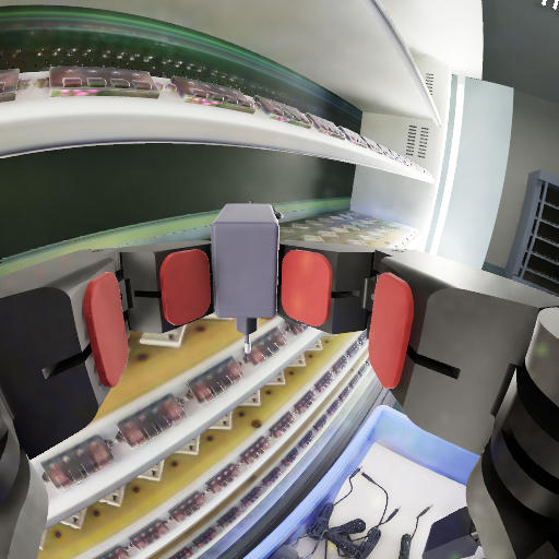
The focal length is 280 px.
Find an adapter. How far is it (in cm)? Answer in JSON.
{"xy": [254, 270], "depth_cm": 13.5}
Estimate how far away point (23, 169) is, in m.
0.252
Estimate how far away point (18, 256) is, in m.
0.283
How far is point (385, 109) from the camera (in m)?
0.853
